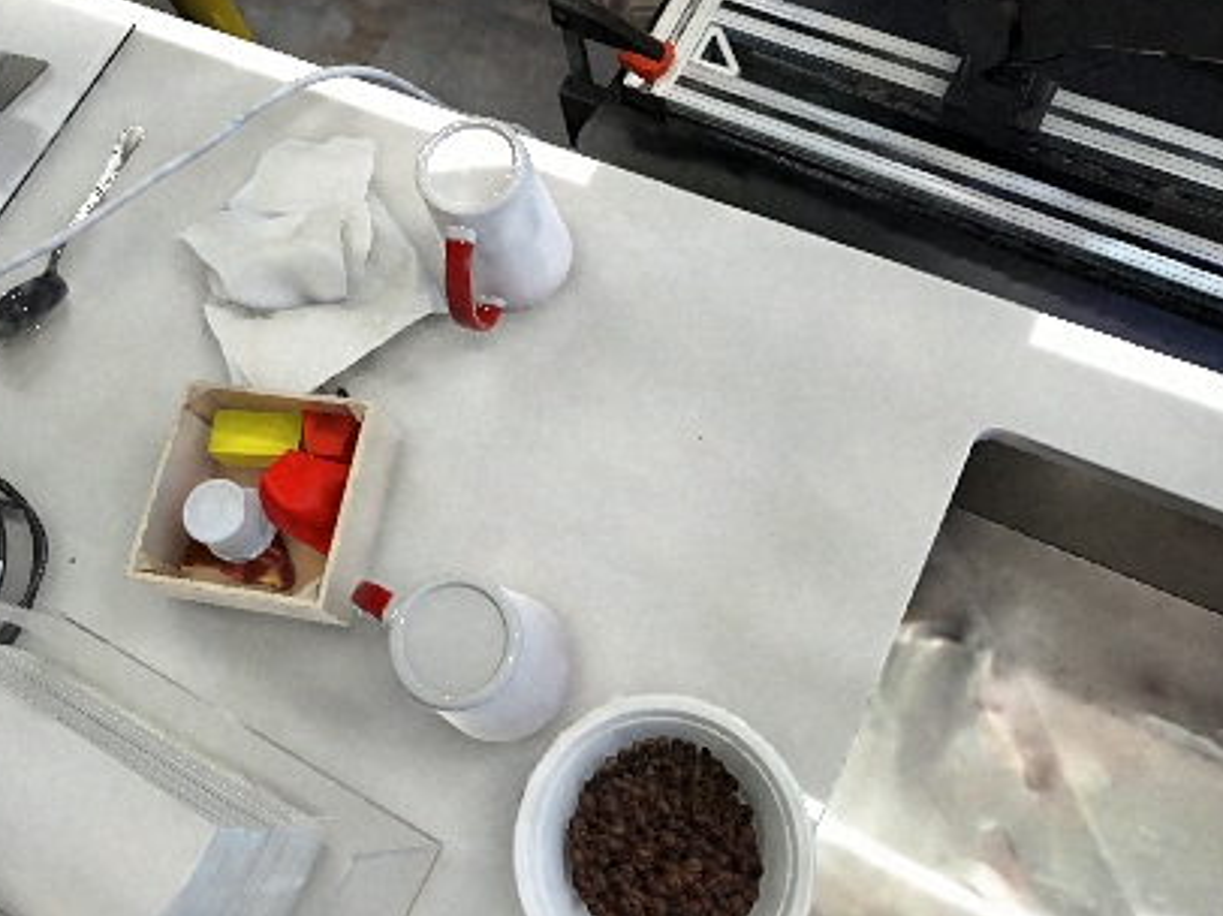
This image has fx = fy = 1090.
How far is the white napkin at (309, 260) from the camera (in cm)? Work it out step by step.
Actual size ≈ 15.1 cm
Edges: (205, 308), (394, 222)
Size in pixels = √((394 - 205)² + (308 - 222)²) = 208 px
Depth = focal length × actual size / size in pixels = 1090 × 15.1 / 208 = 79.1 cm
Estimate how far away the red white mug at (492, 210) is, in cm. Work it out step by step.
Actual size ≈ 13.4 cm
Edges: (469, 117), (518, 309)
Size in pixels = √((518 - 469)² + (309 - 117)²) = 198 px
Depth = focal length × actual size / size in pixels = 1090 × 13.4 / 198 = 73.8 cm
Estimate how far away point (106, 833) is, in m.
0.506
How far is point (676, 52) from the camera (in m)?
0.815
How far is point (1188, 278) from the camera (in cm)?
68.8
